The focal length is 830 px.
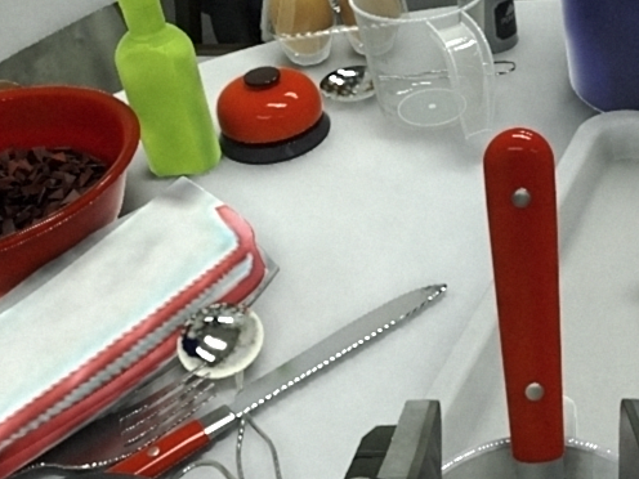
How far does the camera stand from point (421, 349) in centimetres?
39.1

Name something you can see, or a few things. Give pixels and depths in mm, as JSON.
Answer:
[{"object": "spoon", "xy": [535, 188], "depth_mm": 194}, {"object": "clear measuring jug", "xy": [414, 40], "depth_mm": 475}, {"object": "folded towel", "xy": [121, 277], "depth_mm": 425}, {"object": "green bottle", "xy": [152, 85], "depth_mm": 500}]

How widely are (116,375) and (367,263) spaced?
12.8 centimetres

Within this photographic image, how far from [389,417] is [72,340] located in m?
0.142

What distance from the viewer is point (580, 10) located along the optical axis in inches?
18.46

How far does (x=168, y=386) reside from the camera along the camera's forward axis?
1.298ft

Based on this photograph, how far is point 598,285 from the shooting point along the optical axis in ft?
1.278

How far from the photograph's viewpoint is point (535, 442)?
0.212 metres

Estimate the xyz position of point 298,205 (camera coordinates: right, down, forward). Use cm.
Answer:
(-1.0, -2.0, 49.5)

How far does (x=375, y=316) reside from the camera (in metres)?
0.408

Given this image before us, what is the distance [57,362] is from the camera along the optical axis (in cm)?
39.5

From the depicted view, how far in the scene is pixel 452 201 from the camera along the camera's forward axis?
1.543ft

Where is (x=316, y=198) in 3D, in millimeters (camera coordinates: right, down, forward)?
(0, -24, 497)
